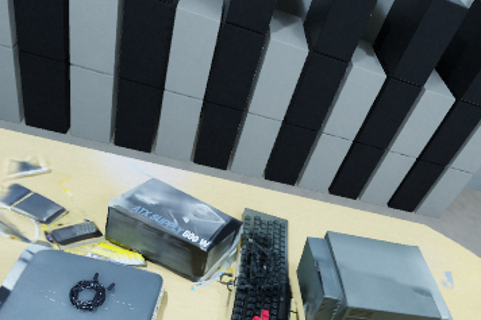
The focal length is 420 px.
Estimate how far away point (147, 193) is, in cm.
101.0
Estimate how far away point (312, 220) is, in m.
1.329
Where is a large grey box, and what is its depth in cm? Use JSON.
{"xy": [388, 319], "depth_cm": 88.1}
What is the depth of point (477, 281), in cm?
140.8
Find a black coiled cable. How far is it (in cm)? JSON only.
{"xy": [85, 285], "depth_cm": 83.1}
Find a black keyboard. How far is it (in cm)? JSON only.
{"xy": [277, 297], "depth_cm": 102.9}
